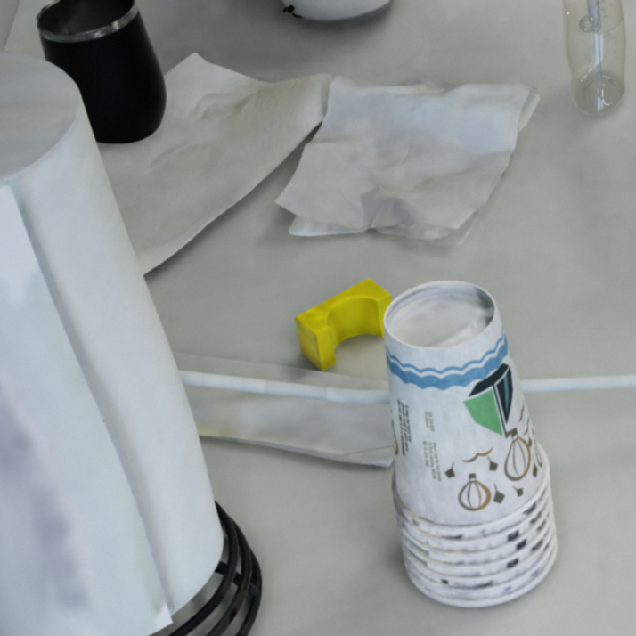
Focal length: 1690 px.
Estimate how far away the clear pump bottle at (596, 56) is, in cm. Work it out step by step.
Physical size ≈ 4.9 cm
Endpoints: (564, 57), (627, 56)
Size in pixels = √((627 - 564)² + (57 - 56)²) = 63 px
Distance = focal length × physical size / size in pixels = 1690 × 4.9 / 63 = 131.4 cm
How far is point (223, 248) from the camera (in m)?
1.249
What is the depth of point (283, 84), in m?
1.392
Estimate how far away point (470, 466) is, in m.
0.881
